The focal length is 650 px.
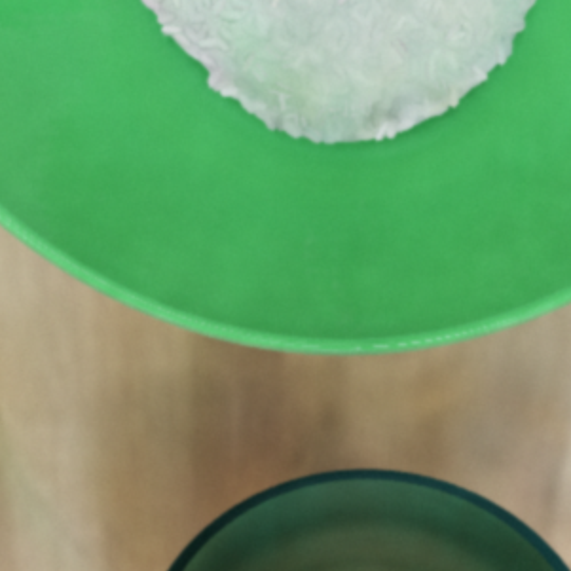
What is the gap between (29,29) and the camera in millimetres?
135

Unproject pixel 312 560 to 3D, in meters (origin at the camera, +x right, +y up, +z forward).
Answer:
(0.006, -0.061, 0.135)

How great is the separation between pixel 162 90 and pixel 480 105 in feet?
0.231

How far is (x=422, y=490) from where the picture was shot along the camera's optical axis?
0.414 ft

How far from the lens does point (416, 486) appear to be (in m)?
0.126

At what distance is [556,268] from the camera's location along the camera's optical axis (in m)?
0.106

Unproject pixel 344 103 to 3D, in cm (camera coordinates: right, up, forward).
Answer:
(1.4, 4.0, 15.7)

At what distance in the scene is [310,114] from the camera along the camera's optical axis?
0.158m

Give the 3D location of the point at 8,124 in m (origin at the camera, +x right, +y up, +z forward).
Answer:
(-0.046, 0.026, 0.121)

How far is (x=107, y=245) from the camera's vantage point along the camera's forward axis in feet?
0.377

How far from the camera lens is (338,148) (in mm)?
160

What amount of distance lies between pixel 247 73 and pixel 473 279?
0.076 metres

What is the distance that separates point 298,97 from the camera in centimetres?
15.8

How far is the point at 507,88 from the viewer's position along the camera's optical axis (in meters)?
0.150
